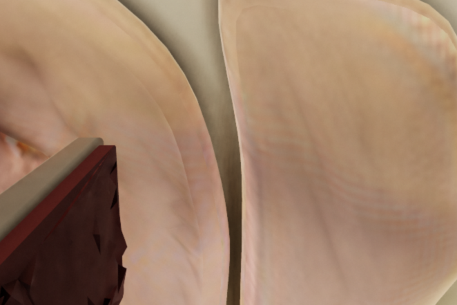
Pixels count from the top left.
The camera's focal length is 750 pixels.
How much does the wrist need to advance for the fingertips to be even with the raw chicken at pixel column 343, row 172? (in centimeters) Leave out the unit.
3.0
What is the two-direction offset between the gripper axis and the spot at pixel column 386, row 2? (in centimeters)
right by 0.5, up by 2.6
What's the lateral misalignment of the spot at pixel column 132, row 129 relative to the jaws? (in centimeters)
left by 3.9
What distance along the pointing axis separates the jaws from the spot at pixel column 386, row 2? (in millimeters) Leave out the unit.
32
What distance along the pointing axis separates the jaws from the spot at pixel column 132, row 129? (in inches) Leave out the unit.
1.4
